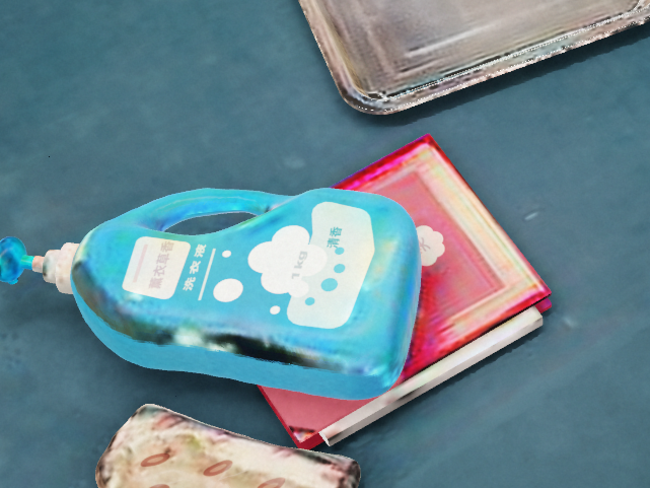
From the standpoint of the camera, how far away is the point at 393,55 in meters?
1.305

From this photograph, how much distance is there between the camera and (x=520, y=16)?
4.301ft

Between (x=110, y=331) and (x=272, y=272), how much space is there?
11.2 centimetres

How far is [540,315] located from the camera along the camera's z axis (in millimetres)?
1153

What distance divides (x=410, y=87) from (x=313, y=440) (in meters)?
0.295

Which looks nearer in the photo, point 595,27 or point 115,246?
point 115,246

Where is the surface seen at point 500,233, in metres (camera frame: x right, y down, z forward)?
(0.119, -0.007, 1.187)

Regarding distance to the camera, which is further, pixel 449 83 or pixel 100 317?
pixel 449 83

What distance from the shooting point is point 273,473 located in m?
1.103

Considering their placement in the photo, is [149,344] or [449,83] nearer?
[149,344]

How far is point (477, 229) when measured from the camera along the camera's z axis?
1.191 metres

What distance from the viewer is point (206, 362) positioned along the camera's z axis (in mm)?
1119

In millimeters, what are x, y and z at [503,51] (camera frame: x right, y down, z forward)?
(132, -143, 1295)

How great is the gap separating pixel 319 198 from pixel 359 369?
0.410 ft

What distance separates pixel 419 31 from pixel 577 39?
0.398 ft

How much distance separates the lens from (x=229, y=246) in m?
1.128

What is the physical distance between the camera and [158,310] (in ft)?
3.637
